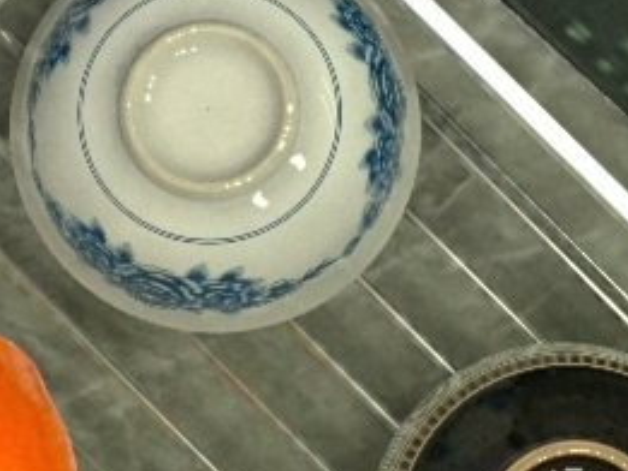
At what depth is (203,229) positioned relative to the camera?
103.0 centimetres

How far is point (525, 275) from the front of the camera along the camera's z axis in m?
1.122

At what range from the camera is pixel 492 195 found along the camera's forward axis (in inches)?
44.27

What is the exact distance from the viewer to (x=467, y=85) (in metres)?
1.129

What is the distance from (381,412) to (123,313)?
0.314 ft

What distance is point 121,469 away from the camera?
1.112m

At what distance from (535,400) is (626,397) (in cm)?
2.6

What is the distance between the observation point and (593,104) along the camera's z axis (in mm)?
1128

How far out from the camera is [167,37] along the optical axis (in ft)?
3.357

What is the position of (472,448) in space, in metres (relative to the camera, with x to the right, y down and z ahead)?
(0.044, 0.060, 1.021)

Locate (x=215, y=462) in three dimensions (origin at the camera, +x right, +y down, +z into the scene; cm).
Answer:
(-2.9, 6.7, 106.9)

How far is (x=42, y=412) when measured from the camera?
925mm
